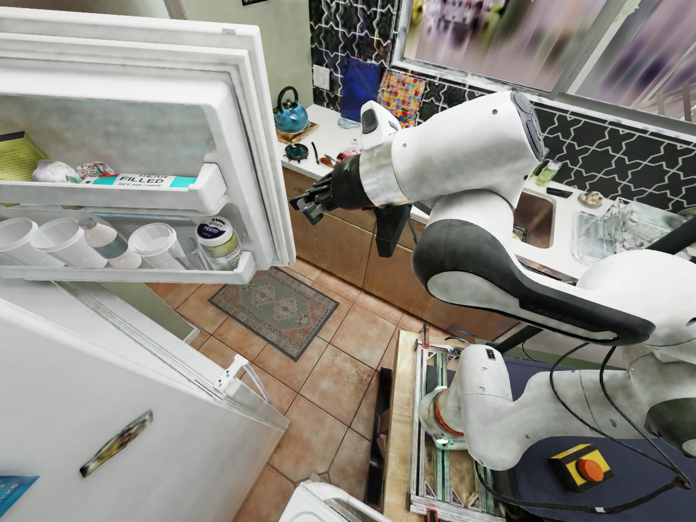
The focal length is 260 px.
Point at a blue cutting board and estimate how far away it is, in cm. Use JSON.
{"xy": [366, 81], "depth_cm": 152.7}
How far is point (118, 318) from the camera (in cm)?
69.0
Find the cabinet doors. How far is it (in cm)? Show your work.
Pixel: (348, 243)
Endpoints: (315, 237), (368, 261)
Size in pixels = sqrt((368 - 315)**2 + (261 - 237)**2) = 58 px
Actual size ~ 39.6 cm
Distance from the camera = focal length * actual size / size in pixels = 260 * 39.6 / 58 = 177.5 cm
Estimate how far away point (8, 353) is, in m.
0.204
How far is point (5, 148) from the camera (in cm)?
40.2
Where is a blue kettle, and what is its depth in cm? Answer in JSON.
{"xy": [283, 123], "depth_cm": 143.6}
